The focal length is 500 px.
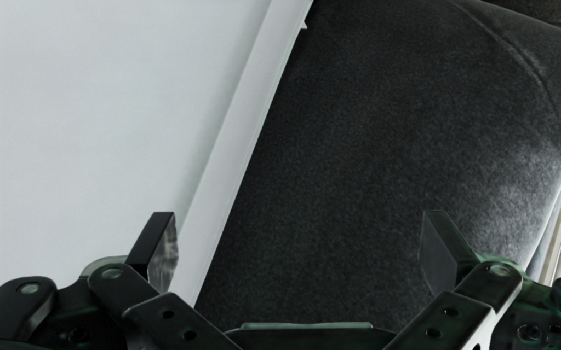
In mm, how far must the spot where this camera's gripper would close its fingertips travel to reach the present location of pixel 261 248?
314

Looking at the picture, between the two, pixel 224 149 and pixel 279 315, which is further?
pixel 279 315

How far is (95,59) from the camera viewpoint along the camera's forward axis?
0.278 metres

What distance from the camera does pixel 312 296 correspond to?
18.25 inches

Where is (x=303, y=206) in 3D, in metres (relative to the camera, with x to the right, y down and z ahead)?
(0.024, 0.033, 0.508)

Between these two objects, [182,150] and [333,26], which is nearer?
[182,150]

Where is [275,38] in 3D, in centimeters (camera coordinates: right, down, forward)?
(-0.4, -10.7, 39.0)

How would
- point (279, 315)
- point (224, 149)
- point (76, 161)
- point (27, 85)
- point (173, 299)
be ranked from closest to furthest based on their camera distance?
point (173, 299), point (27, 85), point (76, 161), point (224, 149), point (279, 315)

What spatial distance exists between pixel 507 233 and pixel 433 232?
42.2 centimetres

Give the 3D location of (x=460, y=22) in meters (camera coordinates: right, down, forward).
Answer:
(0.225, -0.192, 0.626)

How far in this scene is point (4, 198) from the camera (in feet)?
0.818

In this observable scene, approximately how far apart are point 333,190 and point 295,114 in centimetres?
11.4

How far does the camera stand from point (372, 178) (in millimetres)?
519

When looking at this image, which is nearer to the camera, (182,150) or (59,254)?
(59,254)

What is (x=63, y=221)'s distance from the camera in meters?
0.278

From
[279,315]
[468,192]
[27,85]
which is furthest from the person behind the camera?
[468,192]

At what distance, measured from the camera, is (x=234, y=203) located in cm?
53.5

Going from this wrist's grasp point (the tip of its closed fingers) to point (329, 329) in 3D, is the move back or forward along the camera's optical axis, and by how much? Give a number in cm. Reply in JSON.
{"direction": "back", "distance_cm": 7.5}

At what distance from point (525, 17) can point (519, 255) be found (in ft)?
1.071

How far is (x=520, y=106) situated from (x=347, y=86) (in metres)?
0.197

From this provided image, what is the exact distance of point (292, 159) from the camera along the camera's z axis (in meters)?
0.542

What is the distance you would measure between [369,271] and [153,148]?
9.93 inches

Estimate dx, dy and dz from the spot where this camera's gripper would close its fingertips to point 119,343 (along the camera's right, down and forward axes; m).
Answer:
(-0.048, 0.028, -0.057)

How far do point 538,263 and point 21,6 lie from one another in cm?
66.0

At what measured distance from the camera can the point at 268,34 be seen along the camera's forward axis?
0.381 meters

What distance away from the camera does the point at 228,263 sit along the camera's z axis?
0.500m

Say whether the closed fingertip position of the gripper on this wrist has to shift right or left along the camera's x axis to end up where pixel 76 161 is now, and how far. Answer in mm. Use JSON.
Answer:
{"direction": "left", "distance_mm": 119}
